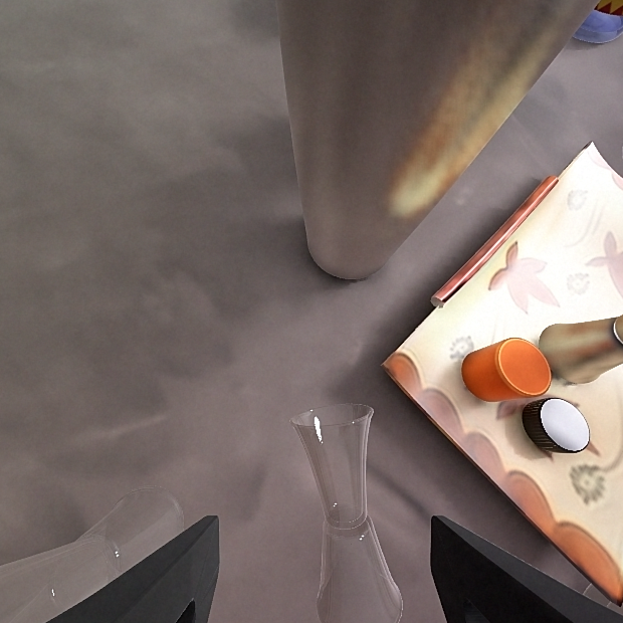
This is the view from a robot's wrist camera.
How far is it from the clear jigger located at (366, 584) over to the point at (550, 360), in mm? -> 160 mm
Of the clear jigger located at (366, 584) and the point at (310, 280), which lies nearer to the camera? -> The clear jigger located at (366, 584)
Is the point at (292, 530) or the point at (550, 360) the nearer one? -> The point at (292, 530)
What's the extra depth of the point at (53, 17) beyond the point at (219, 207), in mm? -> 72 mm
